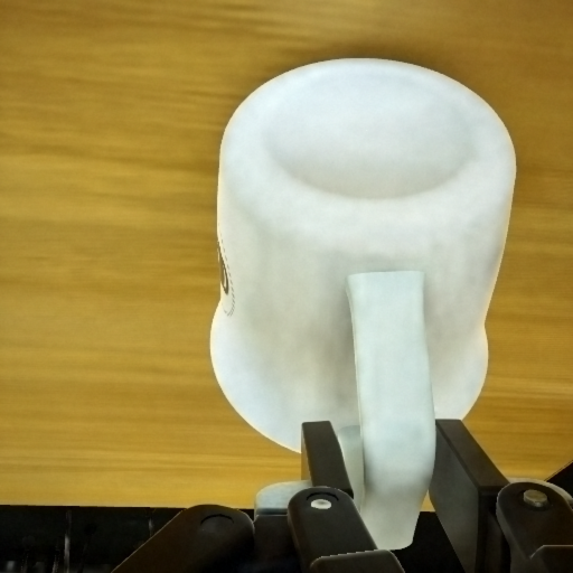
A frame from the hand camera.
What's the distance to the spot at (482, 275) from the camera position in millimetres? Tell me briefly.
It's roughly 172 millimeters from the lens.
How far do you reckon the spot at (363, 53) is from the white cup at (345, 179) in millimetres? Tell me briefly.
Around 57 millimeters.
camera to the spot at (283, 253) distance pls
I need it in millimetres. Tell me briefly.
Maybe 160 millimeters.
